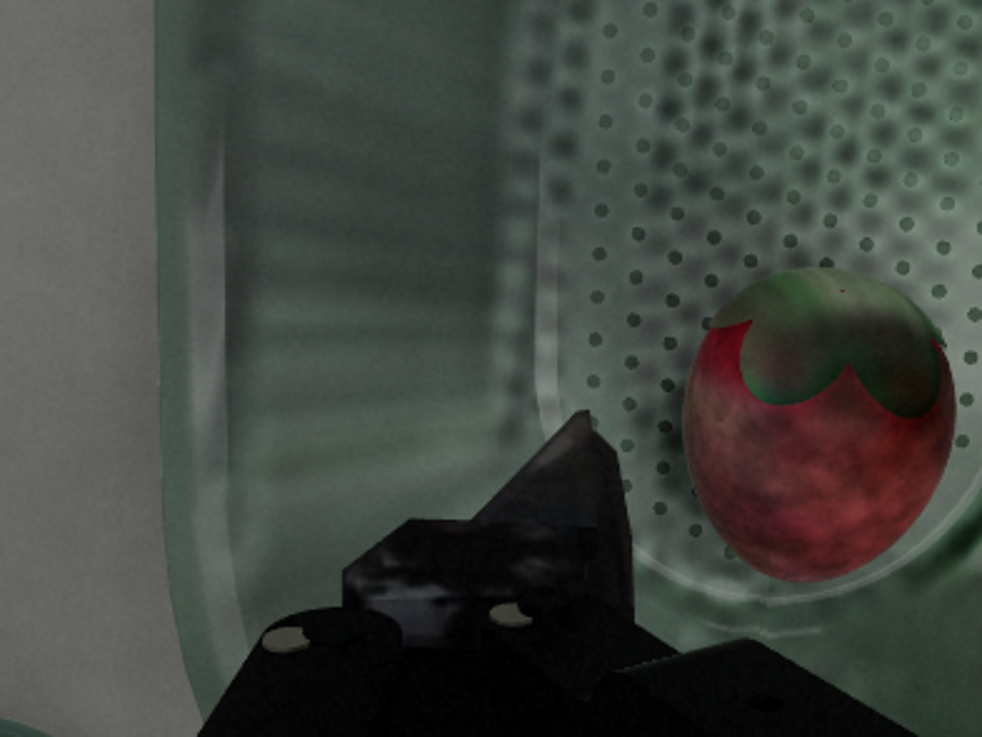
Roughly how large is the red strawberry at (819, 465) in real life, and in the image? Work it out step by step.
Physical size ≈ 5.7 cm
Edge pixels: (819, 267), (819, 581)
Apparent size = 581 − 267 = 314 px
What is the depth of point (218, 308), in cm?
15.5
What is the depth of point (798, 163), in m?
0.242
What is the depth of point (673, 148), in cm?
24.2
